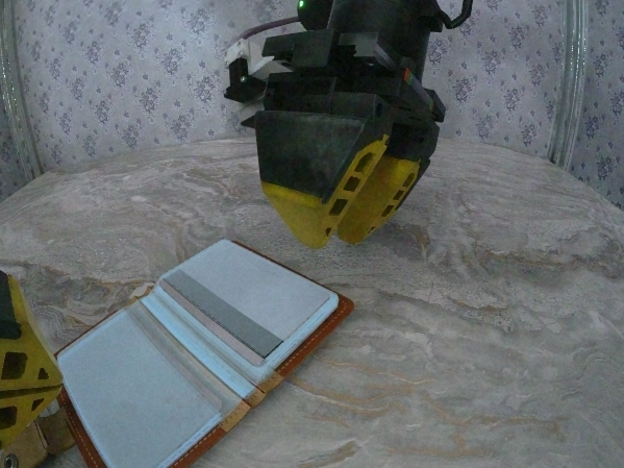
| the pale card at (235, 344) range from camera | 4.9 inches |
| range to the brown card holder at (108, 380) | 4.2 inches |
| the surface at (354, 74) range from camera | 4.9 inches |
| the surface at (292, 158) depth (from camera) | 5.0 inches |
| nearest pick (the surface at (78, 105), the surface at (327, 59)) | the surface at (327, 59) |
